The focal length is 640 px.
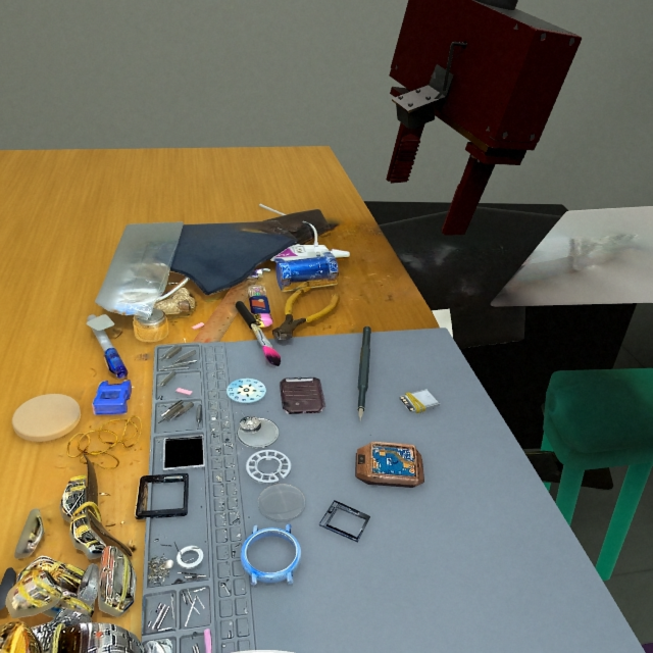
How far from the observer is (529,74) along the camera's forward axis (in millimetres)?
445

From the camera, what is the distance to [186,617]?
414 millimetres

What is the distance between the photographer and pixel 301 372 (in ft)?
2.08

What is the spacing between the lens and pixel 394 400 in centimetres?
60.7

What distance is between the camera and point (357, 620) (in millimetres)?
418

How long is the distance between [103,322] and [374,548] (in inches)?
14.19

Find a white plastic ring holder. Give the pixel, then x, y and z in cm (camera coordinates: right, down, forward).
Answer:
[247, 470], at (-6.4, 11.6, 51.9)

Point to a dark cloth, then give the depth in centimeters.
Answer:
(219,269), 75.9 centimeters

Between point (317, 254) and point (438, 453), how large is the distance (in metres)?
0.32

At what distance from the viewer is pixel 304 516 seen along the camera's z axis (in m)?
0.49

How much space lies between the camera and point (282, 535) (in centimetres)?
46.7

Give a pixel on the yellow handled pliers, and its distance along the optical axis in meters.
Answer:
(278, 333), 0.674 meters

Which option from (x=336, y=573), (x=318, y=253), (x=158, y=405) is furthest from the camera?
(x=318, y=253)

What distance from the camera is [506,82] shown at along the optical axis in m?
0.45

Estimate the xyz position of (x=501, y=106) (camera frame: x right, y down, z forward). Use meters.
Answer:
(0.124, -0.156, 0.458)

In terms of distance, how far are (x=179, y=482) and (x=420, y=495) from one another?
192 millimetres

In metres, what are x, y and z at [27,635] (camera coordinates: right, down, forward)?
(-0.163, 0.168, 0.351)

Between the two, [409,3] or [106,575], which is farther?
[409,3]

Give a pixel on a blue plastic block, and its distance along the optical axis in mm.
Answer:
(115, 399), 573 mm

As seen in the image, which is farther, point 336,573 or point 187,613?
point 336,573

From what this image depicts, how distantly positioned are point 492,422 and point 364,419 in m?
0.12
